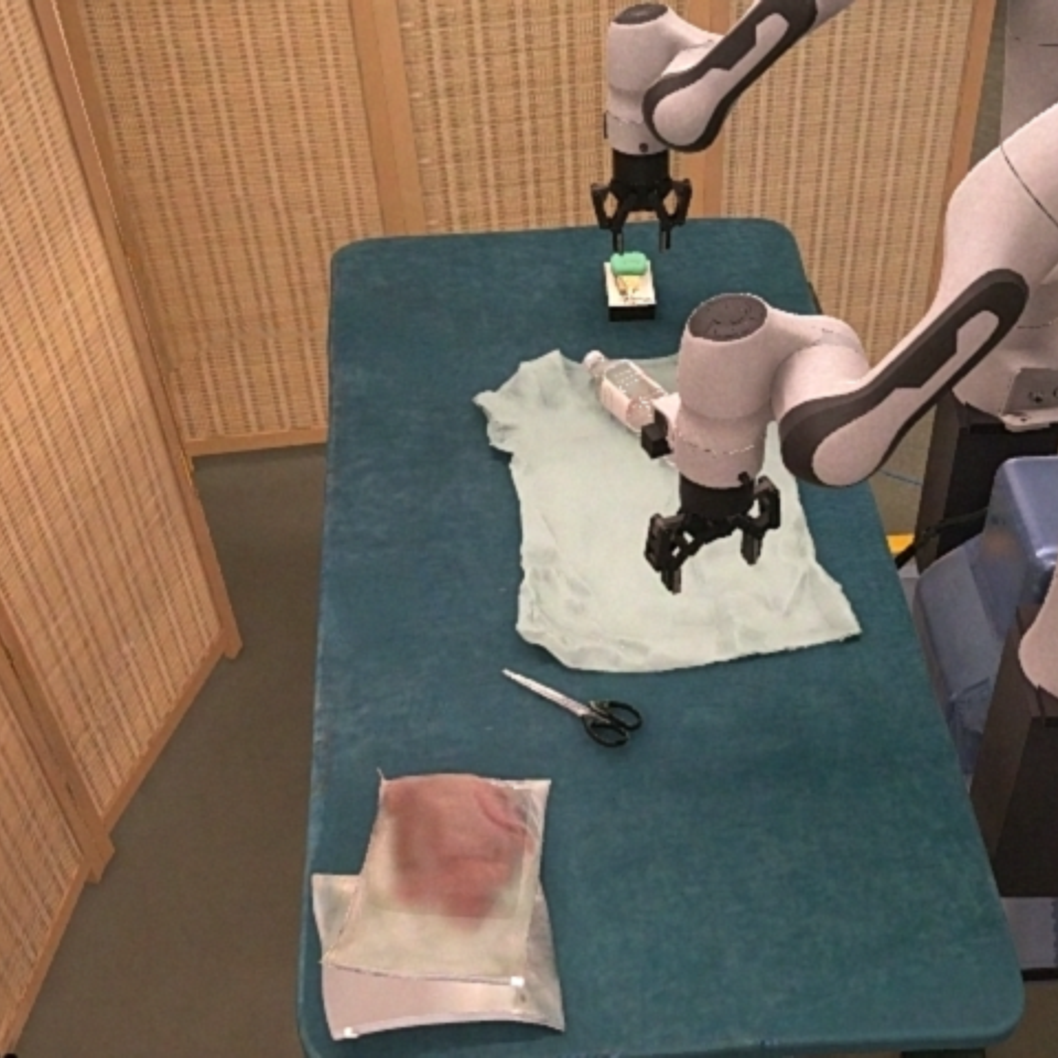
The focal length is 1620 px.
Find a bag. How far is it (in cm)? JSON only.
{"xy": [430, 911], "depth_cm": 156.1}
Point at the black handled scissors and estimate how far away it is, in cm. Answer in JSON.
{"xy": [594, 719], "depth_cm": 179.1}
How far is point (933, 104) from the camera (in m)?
2.927
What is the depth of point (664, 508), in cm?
204.8
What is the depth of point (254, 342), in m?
3.073
